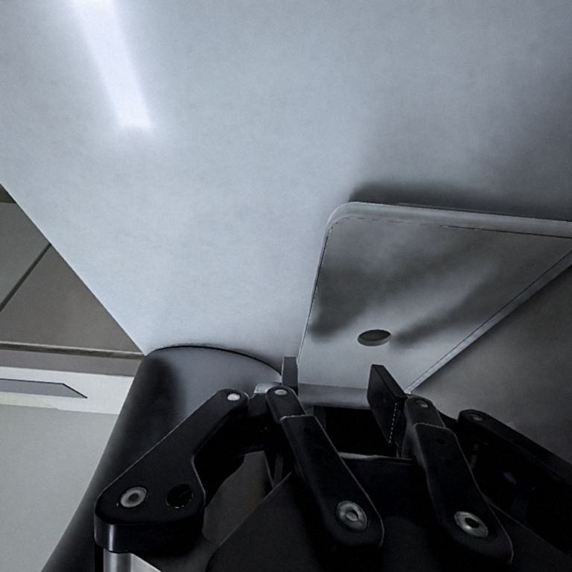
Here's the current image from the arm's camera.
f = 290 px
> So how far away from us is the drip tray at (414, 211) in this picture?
0.104 metres
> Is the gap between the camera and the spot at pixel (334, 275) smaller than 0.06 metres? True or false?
false
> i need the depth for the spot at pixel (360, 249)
0.114 metres
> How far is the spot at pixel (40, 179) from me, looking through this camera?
0.125 metres
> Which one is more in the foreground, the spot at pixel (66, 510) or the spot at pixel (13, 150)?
the spot at pixel (13, 150)
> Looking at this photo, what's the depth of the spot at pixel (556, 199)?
0.117 metres
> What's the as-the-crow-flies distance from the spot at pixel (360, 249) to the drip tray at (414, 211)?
0.023 metres
